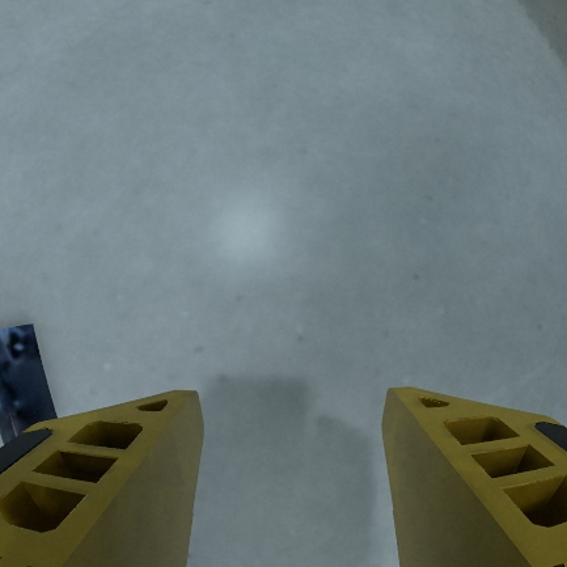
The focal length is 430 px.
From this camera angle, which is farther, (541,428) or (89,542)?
(541,428)

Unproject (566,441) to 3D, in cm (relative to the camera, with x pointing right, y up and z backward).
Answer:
(4.6, -2.6, -5.5)

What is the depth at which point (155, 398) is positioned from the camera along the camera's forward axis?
84 millimetres

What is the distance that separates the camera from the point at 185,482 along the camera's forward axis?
0.080 metres

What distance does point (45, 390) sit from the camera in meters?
0.158

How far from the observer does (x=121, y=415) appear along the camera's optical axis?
74 mm

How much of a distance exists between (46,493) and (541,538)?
0.063m

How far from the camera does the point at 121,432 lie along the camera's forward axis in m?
0.072

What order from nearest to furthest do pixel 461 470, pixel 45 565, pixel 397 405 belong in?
pixel 45 565 < pixel 461 470 < pixel 397 405

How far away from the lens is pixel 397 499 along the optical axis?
0.081 meters

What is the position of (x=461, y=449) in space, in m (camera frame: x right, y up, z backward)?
(0.028, -0.026, -0.059)

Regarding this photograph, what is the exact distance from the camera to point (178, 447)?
3.03 inches

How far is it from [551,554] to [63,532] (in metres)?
0.054

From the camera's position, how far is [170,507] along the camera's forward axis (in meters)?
0.070

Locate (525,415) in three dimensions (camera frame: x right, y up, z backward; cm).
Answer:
(4.5, -2.5, -6.8)

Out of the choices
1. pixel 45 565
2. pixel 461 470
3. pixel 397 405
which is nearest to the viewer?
pixel 45 565

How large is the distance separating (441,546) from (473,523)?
13mm

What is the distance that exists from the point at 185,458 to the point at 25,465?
1.40 inches

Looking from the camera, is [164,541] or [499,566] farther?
[164,541]

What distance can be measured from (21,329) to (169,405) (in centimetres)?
11.7

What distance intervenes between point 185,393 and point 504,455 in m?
0.064

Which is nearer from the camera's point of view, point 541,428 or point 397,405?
point 541,428

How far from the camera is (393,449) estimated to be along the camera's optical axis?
0.283ft
